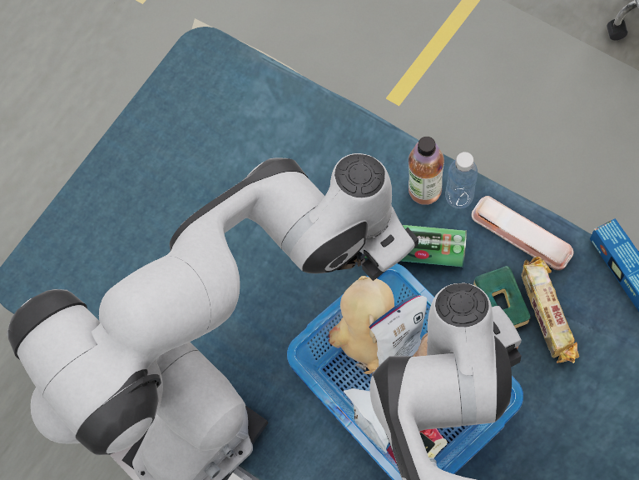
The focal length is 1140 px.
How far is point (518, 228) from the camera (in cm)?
210.0
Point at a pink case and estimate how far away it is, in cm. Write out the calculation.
Position in the image: (517, 232)
Opposite edges: (476, 205), (568, 261)
Size in the image = √((568 − 476)² + (261 − 205)²) = 108 px
Physical size ≈ 19.9 cm
Distance from the camera = focal length × physical size / size in the image = 1140 × 19.9 / 108 = 210.1 cm
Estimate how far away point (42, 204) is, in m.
3.026
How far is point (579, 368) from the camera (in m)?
2.026
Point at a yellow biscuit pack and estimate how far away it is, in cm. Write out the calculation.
Position in the image: (535, 272)
Opposite edges: (531, 260), (567, 360)
Size in the image = √((567 − 531)² + (360 − 260)²) = 106 px
Physical size ≈ 18.9 cm
Distance from the camera = focal length × physical size / size in the image = 1140 × 18.9 / 106 = 203.3 cm
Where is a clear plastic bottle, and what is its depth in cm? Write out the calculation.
Position in the image: (458, 188)
Opposite edges: (446, 182), (475, 186)
Size in the image = √((475 − 446)² + (186 − 182)²) = 29 px
Physical size ≈ 5.1 cm
Distance from the camera = focal length × physical size / size in the image = 1140 × 5.1 / 29 = 200.5 cm
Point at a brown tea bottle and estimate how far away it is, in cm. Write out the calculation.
Position in the image: (423, 192)
Opposite edges: (409, 173), (442, 173)
Size in the image = 442 − 409 = 33 px
Physical size ≈ 5.9 cm
Distance from the camera = focal length × physical size / size in the image = 1140 × 5.9 / 33 = 203.8 cm
